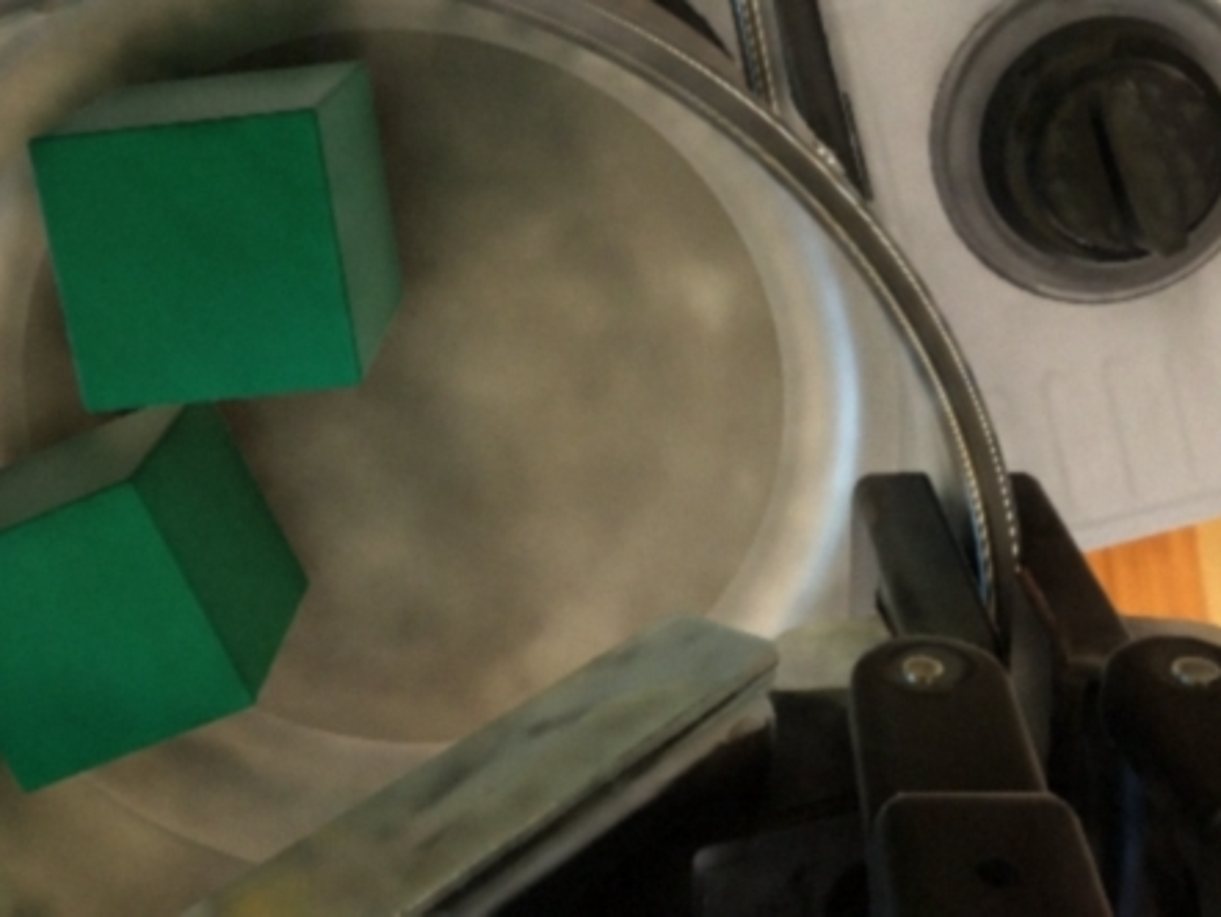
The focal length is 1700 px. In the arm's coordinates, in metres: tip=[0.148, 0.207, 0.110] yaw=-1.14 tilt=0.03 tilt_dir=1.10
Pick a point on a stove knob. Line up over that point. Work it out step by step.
Stove knob: at (1106, 189)
Spot straight below the gripper: (852, 320)
Gap right in the image ~ 0.034 m
Gap up in the image ~ 0.021 m
Image right, in the arm's axes = (cos(yaw), sin(yaw)) = (cos(-1.14), sin(-1.14)) = (0.418, -0.909)
Image up, in the arm's axes = (-sin(yaw), cos(yaw)) = (0.909, 0.418)
Move = gap right * image right + gap up * image up = 0.034 * (0.418, -0.909) + 0.021 * (0.909, 0.418) = (0.033, -0.022) m
Goal = tip + move = (0.148, 0.207) + (0.033, -0.022) = (0.181, 0.185) m
Length of the move = sqrt(0.033**2 + (-0.022)**2) = 0.040 m
Lined up to begin with (within 0.02 m)? 0.040 >= 0.02, so no
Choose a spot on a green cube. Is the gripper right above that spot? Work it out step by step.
Green cube: at (269, 272)
Spot straight below the gripper: (852, 320)
Gap right in the image ~ -0.068 m
Gap up in the image ~ 0.027 m
Image right, in the arm's axes = (cos(yaw), sin(yaw)) = (cos(-1.14), sin(-1.14)) = (0.418, -0.909)
Image up, in the arm's axes = (-sin(yaw), cos(yaw)) = (0.909, 0.418)
Move = gap right * image right + gap up * image up = -0.068 * (0.418, -0.909) + 0.027 * (0.909, 0.418) = (-0.004, 0.073) m
Goal = tip + move = (0.148, 0.207) + (-0.004, 0.073) = (0.144, 0.280) m
Length of the move = sqrt((-0.004)**2 + 0.073**2) = 0.073 m
Lined up (within 0.02 m)? 0.073 >= 0.02, so no
